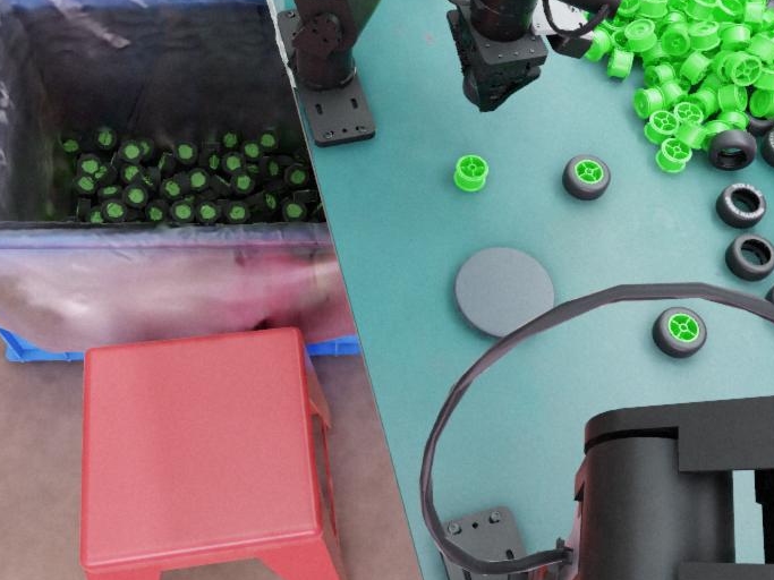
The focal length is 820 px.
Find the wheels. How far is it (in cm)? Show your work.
Pixel: (132, 197)
Edge pixels: (77, 175), (309, 175)
Size in pixels = 309 − 77 = 232 px
Actual size ≈ 44.7 cm
Depth = focal length × actual size / size in pixels = 820 × 44.7 / 232 = 158.0 cm
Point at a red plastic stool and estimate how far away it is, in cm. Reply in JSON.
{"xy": [220, 479], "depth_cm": 95.8}
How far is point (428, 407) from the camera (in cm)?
76.7
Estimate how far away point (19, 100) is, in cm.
138.5
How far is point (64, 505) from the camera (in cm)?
137.4
